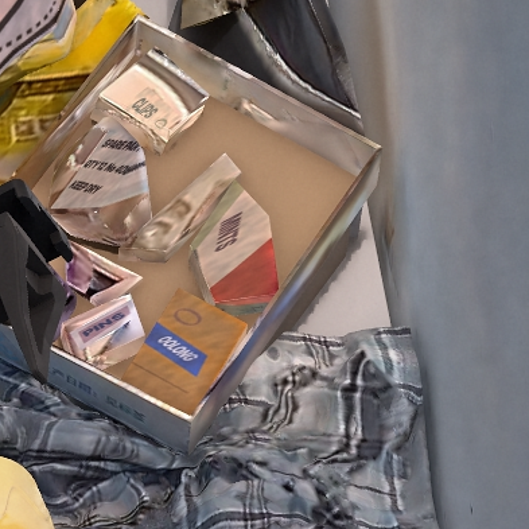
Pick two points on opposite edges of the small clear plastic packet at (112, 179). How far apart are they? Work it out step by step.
True size ≈ 7.0 cm
Opposite edges: (62, 227), (143, 152)
Apparent size = sqrt((143 - 62)^2 + (227 - 152)^2) = 110 px
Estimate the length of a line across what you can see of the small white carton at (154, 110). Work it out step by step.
True size ≈ 5.4 cm
Opposite edges: (118, 77), (181, 134)
Apparent size = sqrt((181 - 118)^2 + (134 - 77)^2) = 85 px
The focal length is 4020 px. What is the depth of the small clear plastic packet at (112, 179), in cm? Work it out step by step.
Depth = focal length * true size / apparent size = 4020 * 7.0 / 110 = 255.8 cm
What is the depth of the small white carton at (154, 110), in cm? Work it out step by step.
Depth = focal length * true size / apparent size = 4020 * 5.4 / 85 = 255.4 cm
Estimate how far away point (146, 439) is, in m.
2.420
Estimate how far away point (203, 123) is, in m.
2.555
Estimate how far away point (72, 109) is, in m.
2.513
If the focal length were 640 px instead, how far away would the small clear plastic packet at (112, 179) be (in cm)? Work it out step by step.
Depth = focal length * true size / apparent size = 640 * 7.0 / 110 = 40.7 cm
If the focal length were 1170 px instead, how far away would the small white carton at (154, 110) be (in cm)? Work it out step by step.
Depth = focal length * true size / apparent size = 1170 * 5.4 / 85 = 74.3 cm
